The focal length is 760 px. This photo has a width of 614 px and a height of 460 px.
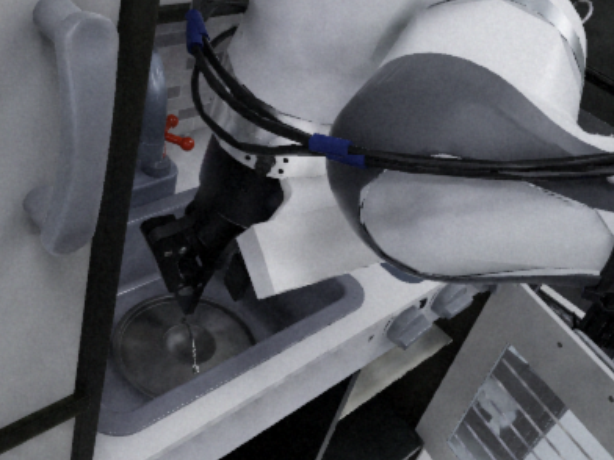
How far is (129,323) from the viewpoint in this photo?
63.8 cm

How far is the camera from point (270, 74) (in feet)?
1.258

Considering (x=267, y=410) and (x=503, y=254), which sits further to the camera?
(x=267, y=410)

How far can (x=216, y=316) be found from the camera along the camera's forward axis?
66.6 cm

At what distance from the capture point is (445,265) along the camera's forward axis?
30.7 cm

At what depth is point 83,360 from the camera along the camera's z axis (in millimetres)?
381

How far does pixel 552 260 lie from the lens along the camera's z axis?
0.980ft

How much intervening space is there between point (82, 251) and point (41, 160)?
5.8 centimetres

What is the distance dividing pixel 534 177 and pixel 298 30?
0.145 m

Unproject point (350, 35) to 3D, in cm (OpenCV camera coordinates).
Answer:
(2.0, -9.2, 35.5)

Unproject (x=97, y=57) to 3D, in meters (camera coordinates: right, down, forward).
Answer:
(-0.065, -0.054, 0.236)

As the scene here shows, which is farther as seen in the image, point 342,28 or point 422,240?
point 342,28

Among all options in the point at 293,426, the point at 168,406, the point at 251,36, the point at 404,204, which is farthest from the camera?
the point at 293,426

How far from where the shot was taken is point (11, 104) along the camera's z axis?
0.846 feet

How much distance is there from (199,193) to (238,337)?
0.689ft

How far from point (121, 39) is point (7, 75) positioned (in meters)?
0.043

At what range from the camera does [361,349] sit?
2.212 ft

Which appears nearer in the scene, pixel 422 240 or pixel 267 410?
pixel 422 240

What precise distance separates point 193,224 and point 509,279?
235 mm

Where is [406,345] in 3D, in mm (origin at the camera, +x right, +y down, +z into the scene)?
(90, 104, 682)

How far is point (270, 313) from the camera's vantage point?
0.692m

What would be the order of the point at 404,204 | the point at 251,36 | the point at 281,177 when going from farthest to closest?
the point at 281,177 > the point at 251,36 > the point at 404,204

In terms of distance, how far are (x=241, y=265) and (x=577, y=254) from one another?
0.315m
